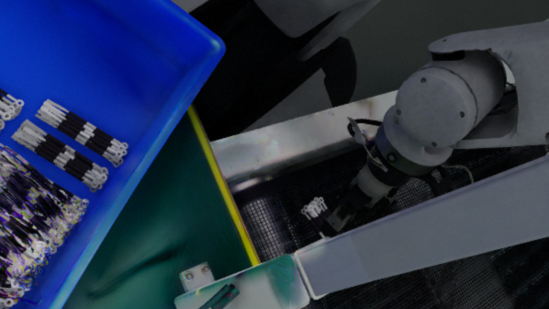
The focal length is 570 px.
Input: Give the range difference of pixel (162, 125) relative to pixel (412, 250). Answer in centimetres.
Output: 26.5 centimeters.
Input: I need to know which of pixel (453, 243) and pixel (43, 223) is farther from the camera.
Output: Pixel (43, 223).
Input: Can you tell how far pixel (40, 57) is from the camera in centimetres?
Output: 67.4 centimeters.
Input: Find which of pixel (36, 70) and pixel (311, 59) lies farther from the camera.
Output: Pixel (311, 59).
